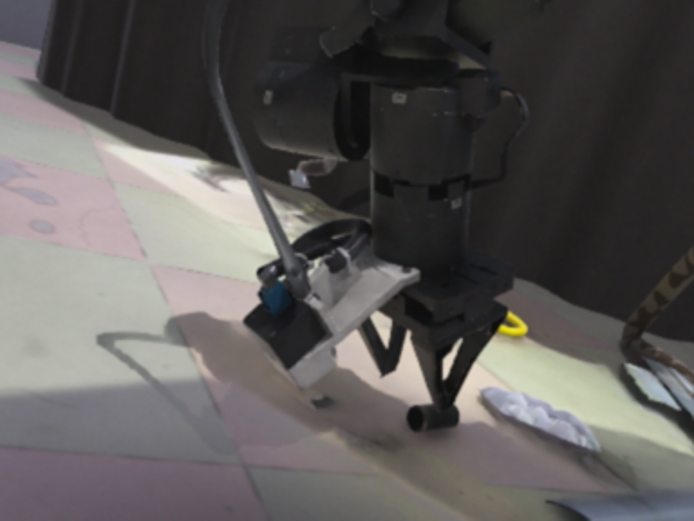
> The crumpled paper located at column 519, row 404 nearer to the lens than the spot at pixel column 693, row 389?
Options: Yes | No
Yes
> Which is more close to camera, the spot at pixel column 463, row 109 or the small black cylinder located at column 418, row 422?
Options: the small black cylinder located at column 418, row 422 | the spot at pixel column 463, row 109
the spot at pixel column 463, row 109
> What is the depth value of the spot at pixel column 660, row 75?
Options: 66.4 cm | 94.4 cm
94.4 cm
